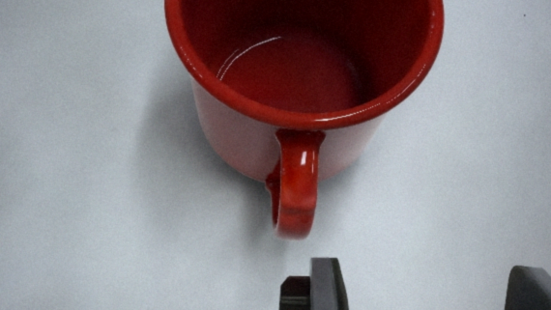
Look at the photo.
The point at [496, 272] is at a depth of 27.1 centimeters.
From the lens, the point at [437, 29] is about 21.3 centimeters away.
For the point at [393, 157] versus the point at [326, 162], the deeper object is the point at [393, 157].
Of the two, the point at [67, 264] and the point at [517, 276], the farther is the point at [67, 264].
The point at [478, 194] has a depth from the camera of 28.3 centimeters.
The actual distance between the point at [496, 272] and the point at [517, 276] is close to 12.2 centimeters.
